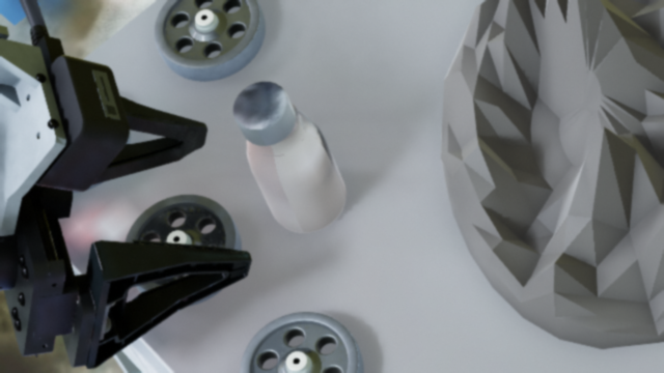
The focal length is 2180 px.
How far is the capped container at [299, 144] from the point at [630, 198]?
a) 13 in
b) 4 in
c) 6 in
d) 9 in
Answer: c
From where this photo was taken, how far away is the capped container at [299, 144]?
a) 38 in
b) 81 in
Answer: a
depth of the point at [550, 107]
a) 61 in
b) 40 in
Answer: b
